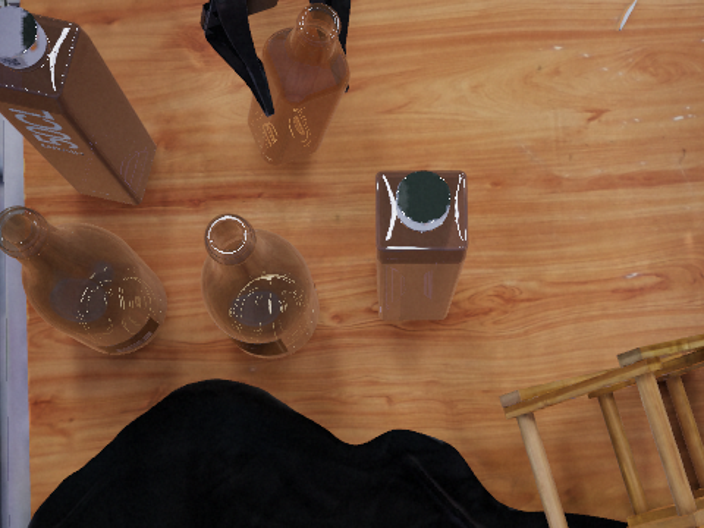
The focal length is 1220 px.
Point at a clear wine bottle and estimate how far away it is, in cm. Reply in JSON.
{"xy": [57, 261], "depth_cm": 79.7}
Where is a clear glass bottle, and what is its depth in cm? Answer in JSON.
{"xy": [316, 72], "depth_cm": 85.5}
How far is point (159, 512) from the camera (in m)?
0.999
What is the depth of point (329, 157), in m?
1.077
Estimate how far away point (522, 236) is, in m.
1.073
